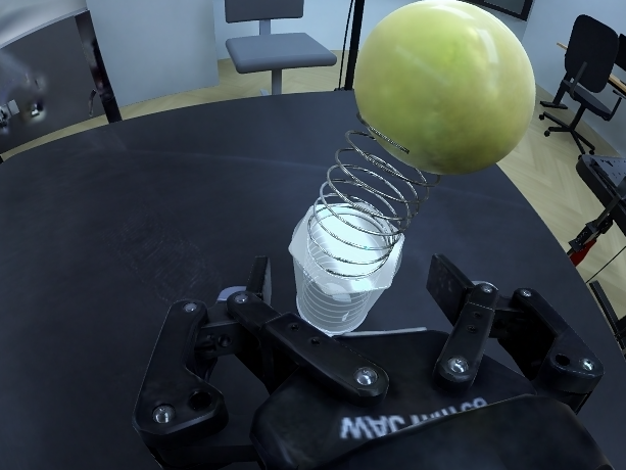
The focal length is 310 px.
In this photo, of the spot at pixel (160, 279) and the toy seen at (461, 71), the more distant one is the spot at pixel (160, 279).
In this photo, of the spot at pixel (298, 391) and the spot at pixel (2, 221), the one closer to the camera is the spot at pixel (298, 391).
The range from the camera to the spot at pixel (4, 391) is 131 mm.
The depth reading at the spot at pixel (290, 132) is 336 mm.
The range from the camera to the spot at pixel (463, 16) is 74 mm.
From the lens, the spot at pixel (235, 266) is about 223 mm away.
